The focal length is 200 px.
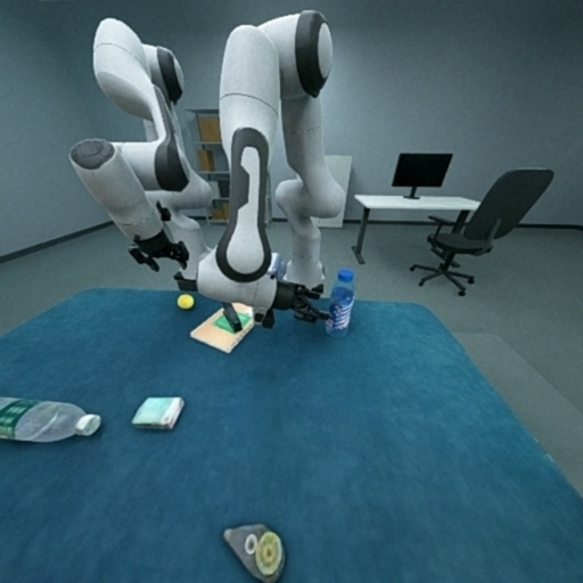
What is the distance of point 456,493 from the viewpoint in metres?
0.335

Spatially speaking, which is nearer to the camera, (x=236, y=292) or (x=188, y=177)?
(x=236, y=292)

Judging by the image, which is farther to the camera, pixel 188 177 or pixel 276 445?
pixel 188 177

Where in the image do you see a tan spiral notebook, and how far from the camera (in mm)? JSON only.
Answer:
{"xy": [211, 333], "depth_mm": 626}

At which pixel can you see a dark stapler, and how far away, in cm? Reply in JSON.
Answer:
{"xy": [236, 328], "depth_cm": 61.8}

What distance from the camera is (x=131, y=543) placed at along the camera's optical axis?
0.289 m

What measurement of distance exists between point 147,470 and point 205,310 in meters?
0.454

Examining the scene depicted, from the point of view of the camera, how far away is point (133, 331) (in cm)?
63.8

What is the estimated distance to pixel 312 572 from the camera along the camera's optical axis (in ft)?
0.888

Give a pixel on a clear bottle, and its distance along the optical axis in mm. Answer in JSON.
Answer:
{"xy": [29, 416], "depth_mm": 370}

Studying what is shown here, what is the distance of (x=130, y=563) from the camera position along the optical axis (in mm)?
276

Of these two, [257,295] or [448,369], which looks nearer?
[257,295]

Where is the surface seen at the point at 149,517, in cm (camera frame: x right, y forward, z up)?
(-22.0, 31.1, -35.1)

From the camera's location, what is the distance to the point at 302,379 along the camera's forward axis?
1.656ft

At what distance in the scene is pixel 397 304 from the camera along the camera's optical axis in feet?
2.513

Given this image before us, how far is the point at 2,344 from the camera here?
593mm

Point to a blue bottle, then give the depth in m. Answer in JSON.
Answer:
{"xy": [337, 306], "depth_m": 0.557}

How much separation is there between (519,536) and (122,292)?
1218 mm

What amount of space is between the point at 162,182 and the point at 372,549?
2.498 ft

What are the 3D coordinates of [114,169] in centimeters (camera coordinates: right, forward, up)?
(-32.1, 36.3, 22.2)

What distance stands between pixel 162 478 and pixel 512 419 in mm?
708
